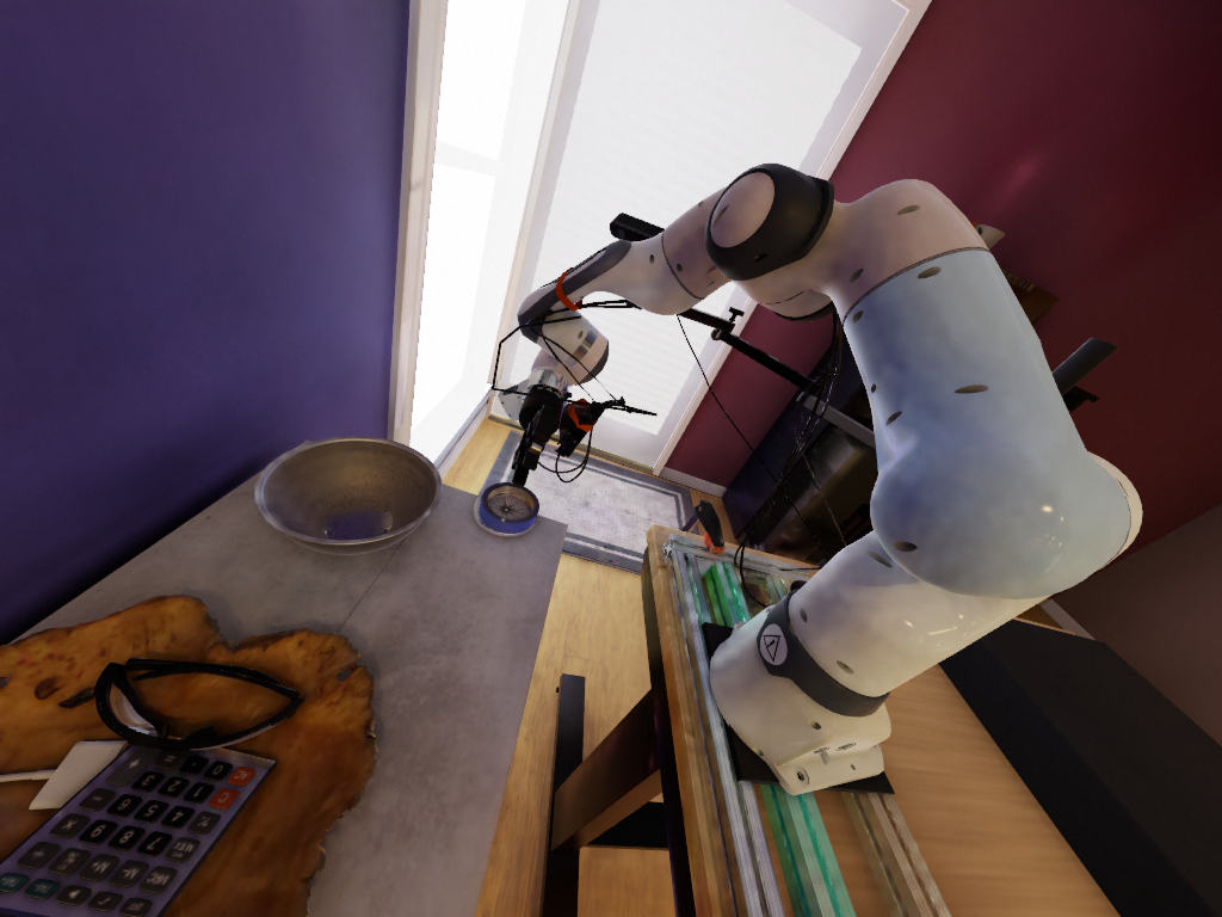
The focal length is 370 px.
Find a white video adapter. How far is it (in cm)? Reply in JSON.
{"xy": [61, 782], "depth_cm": 26.1}
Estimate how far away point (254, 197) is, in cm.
41.9
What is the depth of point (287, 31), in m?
0.393
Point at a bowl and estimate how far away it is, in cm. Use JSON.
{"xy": [366, 475], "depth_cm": 55.8}
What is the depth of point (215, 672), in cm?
31.1
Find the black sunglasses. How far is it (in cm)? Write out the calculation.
Pixel: (130, 717)
Edges: (194, 749), (202, 662)
Apparent size = √((202 - 194)² + (749 - 662)²) = 87 px
True size ≈ 6.7 cm
Distance from the camera = focal length × true size / apparent size = 370 × 6.7 / 87 = 28.5 cm
